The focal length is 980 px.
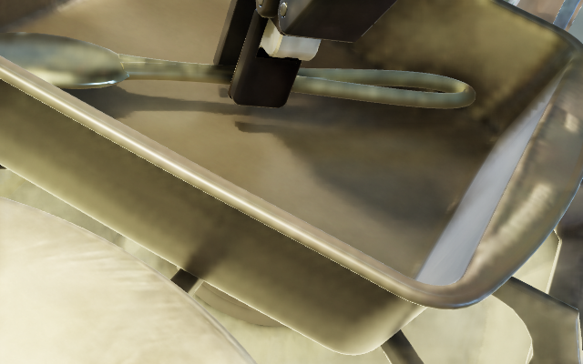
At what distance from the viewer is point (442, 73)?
1.430ft

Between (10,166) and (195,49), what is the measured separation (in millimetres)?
120

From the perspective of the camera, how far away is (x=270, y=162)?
357mm

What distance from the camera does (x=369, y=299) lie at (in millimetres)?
266

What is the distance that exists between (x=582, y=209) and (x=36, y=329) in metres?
0.31

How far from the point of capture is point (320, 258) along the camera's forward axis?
0.27m

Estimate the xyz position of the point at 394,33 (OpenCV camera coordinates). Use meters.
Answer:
(0.046, -0.066, 0.438)

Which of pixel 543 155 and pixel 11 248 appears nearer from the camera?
pixel 11 248

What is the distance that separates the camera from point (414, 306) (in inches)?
10.39

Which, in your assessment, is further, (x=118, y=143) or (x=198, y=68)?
(x=198, y=68)

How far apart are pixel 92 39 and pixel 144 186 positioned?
0.413ft

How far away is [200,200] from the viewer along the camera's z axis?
27.2 cm

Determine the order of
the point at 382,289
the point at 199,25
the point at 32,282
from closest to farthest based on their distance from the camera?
the point at 32,282 < the point at 382,289 < the point at 199,25

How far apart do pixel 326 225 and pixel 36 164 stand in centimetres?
10.0

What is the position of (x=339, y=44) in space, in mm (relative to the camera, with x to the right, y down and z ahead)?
(22, -63, 446)

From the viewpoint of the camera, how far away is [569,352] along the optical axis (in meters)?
0.35

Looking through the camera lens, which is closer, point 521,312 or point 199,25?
point 521,312

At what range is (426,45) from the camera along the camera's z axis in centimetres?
43.5

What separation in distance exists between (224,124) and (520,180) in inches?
4.52

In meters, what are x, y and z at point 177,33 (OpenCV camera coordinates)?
(-0.048, -0.062, 0.411)

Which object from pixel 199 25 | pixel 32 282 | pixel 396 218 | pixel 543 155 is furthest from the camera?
pixel 199 25

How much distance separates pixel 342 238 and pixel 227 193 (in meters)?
0.09

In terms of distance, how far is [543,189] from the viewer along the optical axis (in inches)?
12.20
